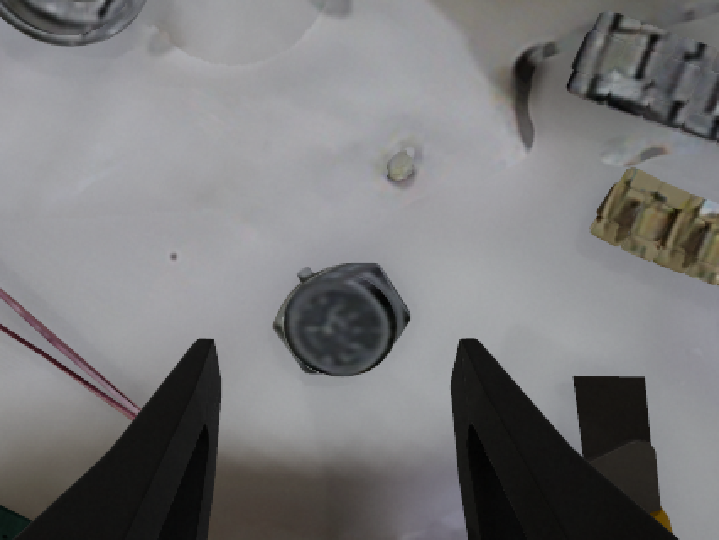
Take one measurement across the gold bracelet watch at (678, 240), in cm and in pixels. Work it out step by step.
True size: about 1.6 cm
Edge pixels: (667, 268), (697, 196)
Size in the image = sqrt((697 - 667)^2 + (268 - 196)^2) = 78 px
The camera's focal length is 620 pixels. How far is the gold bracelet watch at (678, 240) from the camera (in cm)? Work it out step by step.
Depth = focal length * true size / size in the image = 620 * 1.6 / 78 = 12.7 cm
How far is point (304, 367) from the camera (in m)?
0.147
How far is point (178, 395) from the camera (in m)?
0.093
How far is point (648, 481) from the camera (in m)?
0.152
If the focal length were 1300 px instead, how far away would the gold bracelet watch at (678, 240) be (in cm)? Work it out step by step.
Depth = focal length * true size / size in the image = 1300 * 1.6 / 78 = 26.7 cm
